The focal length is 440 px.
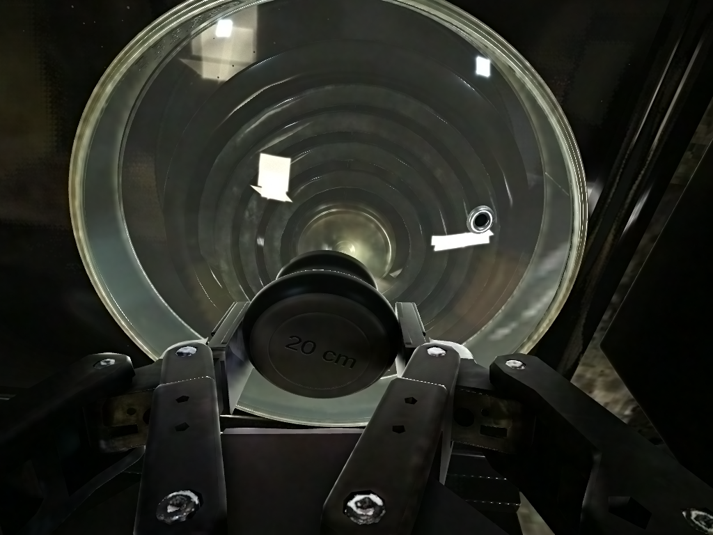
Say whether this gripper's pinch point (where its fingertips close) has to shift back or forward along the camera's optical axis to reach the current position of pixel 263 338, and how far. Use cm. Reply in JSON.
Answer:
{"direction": "back", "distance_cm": 2.7}

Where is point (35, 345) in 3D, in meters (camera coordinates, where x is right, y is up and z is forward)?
(-0.197, -0.048, 0.269)

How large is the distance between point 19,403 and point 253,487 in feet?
0.183

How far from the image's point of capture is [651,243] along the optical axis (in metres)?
0.291

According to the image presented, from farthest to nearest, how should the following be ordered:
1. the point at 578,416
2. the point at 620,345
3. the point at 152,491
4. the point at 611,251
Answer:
the point at 620,345
the point at 611,251
the point at 578,416
the point at 152,491

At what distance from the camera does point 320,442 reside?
0.275ft

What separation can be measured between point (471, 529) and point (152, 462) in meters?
0.050

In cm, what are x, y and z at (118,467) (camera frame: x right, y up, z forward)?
(-5.8, -4.8, 10.7)

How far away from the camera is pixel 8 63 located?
0.190 meters

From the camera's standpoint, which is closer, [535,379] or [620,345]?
[535,379]

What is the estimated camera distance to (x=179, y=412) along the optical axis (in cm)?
8.0

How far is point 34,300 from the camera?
9.94 inches

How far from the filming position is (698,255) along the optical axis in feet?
0.784

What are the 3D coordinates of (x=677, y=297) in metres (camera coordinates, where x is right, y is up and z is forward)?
(0.182, -0.017, 0.249)

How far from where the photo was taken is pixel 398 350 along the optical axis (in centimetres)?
14.1

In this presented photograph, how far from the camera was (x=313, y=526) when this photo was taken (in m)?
0.065

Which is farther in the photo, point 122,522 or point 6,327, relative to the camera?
point 6,327

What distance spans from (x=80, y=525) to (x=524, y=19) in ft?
0.694

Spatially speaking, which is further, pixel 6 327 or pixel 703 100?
pixel 6 327

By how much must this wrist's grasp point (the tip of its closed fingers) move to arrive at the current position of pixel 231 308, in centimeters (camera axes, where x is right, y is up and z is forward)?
(-3.1, 0.7, -1.3)

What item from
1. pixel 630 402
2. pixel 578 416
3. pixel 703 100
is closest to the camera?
pixel 578 416

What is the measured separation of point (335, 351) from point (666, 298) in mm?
223

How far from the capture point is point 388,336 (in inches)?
5.37

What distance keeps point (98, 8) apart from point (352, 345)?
6.75 inches

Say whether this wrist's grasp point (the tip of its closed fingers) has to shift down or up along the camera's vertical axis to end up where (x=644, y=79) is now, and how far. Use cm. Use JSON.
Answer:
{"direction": "up", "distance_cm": 10.3}

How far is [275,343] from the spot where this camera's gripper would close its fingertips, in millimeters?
29
